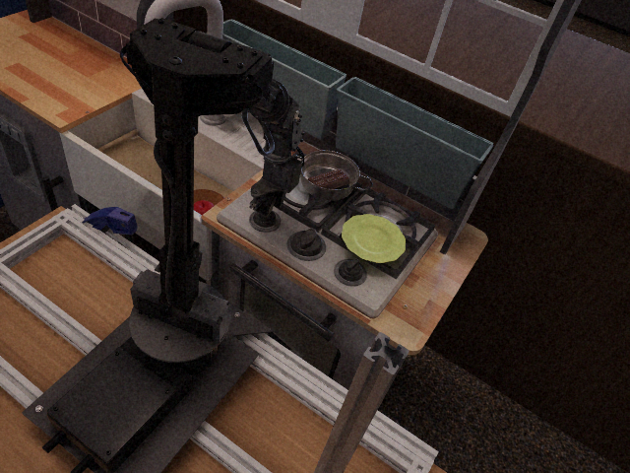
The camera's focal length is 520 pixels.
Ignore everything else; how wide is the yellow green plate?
about 9.6 centimeters
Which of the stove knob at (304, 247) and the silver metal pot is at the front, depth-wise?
the stove knob
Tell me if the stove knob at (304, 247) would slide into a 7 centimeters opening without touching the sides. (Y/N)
Y
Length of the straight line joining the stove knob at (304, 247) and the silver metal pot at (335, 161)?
about 19.3 centimeters
